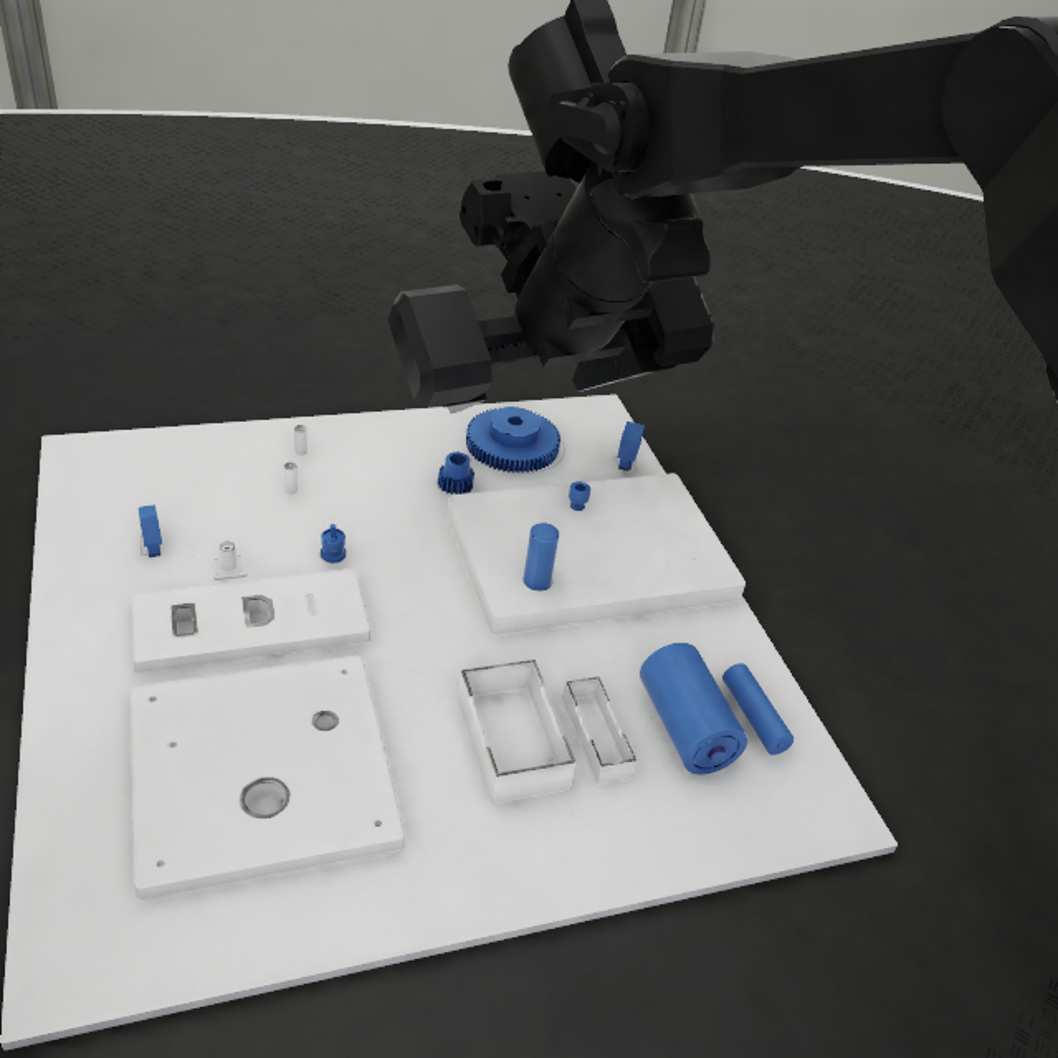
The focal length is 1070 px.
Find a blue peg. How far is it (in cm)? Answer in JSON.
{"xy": [539, 539], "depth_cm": 56.4}
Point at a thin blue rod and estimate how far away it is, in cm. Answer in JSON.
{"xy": [746, 696], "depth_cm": 54.4}
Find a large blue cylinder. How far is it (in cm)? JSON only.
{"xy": [676, 701], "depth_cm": 51.6}
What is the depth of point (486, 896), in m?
0.46
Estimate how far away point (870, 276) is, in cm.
99.0
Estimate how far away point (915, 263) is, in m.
1.02
